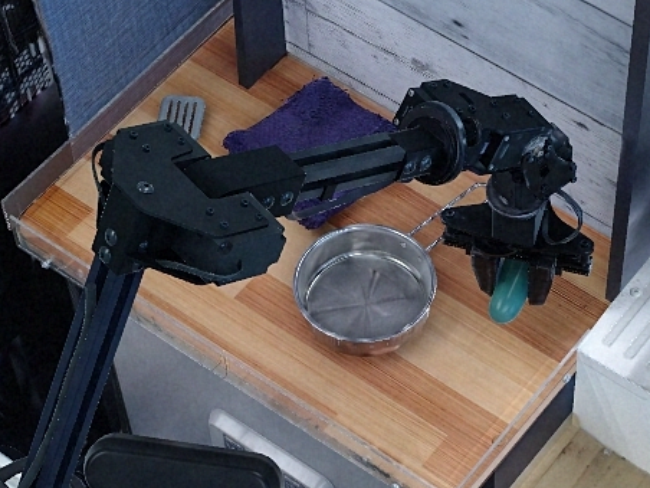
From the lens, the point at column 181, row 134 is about 1.15 m away.
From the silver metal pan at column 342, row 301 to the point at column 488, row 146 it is 0.25 m.
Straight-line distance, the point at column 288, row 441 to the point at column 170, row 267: 0.47 m.
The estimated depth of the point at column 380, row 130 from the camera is 1.57 m.
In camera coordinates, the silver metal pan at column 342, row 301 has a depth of 1.50 m.
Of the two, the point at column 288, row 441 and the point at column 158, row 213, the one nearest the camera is the point at column 158, row 213.
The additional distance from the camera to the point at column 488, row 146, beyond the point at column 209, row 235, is 0.19 m.
